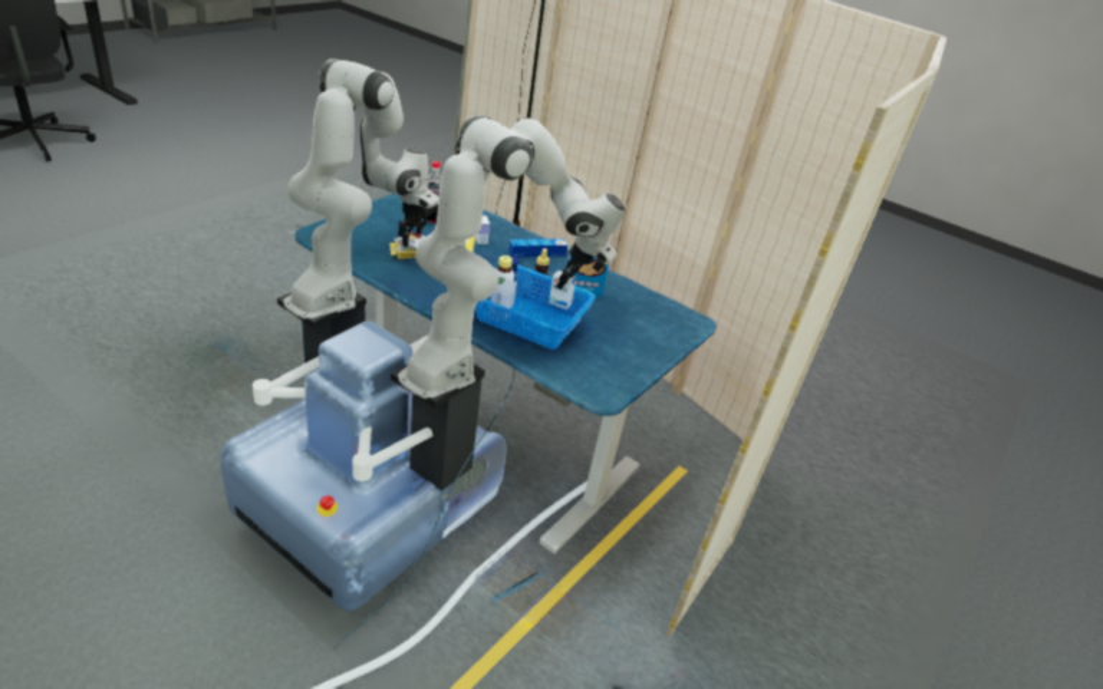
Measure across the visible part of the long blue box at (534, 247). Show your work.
Physical span ≈ 21.8 cm
Edge pixels: (510, 247), (567, 247)
Span in the image = 567 − 510 = 57 px
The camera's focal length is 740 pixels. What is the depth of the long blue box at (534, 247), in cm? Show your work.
Distance from the camera = focal length × physical span / span in the image = 740 × 21.8 / 57 = 283.0 cm
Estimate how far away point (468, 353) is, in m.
2.036
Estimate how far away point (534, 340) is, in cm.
228.5
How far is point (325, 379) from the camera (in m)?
2.174
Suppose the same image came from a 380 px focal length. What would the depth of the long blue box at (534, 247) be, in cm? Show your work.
Distance from the camera = focal length × physical span / span in the image = 380 × 21.8 / 57 = 145.3 cm
